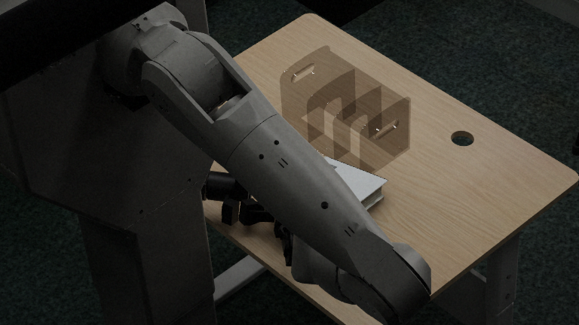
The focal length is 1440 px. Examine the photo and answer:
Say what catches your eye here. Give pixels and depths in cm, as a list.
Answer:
- transparent book stand (380, 135): 285.7 cm

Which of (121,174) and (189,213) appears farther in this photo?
(189,213)

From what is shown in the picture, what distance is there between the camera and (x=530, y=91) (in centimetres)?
404.0

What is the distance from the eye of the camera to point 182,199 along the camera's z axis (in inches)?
97.76

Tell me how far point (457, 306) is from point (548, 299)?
43.0cm

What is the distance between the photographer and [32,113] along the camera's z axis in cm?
213.4

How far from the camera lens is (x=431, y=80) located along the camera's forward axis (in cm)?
410.4

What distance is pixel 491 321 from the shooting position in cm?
298.4

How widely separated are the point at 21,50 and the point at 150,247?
1689 mm

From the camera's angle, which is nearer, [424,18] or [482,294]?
[482,294]

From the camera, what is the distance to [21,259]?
12.118 ft

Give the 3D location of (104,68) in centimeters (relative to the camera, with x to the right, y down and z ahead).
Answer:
(-27.9, -14.2, 217.0)

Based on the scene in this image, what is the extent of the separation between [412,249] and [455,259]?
656mm

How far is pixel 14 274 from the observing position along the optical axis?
3656 millimetres

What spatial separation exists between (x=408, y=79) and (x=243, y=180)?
3.635 ft

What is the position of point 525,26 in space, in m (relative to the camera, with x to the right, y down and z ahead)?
(0.697, -0.401, 4.253)

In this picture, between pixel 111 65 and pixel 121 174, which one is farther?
pixel 121 174

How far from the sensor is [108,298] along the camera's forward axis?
268.9 cm
